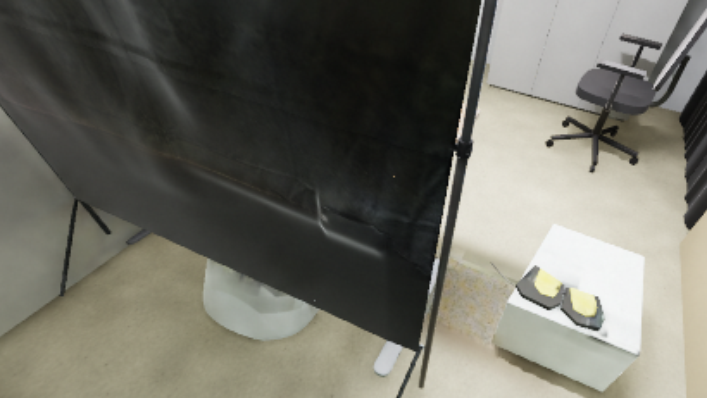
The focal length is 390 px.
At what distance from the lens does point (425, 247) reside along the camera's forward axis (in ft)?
2.82

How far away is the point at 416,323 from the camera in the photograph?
1.07 m

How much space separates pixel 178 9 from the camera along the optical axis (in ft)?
2.57

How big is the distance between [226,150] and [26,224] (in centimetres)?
121.6

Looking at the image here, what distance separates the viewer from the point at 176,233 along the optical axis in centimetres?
154.6

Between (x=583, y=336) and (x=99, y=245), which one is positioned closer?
(x=583, y=336)

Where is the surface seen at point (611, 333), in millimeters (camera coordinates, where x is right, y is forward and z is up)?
(946, 1209, -490)

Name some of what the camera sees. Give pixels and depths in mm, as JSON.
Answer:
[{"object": "white box", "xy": [594, 293], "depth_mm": 1339}]

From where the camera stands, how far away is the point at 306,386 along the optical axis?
1.50 meters

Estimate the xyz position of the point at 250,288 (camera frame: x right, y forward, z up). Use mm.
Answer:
(-375, 1636, -379)

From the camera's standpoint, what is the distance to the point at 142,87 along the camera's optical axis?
41.43 inches

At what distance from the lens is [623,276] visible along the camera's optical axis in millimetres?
1387

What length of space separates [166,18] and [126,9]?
0.11 meters

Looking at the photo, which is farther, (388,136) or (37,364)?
(37,364)

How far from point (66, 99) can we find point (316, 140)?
2.773ft

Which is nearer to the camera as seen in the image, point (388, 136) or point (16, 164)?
point (388, 136)

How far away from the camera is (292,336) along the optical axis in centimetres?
167.2

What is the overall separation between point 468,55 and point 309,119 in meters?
0.35
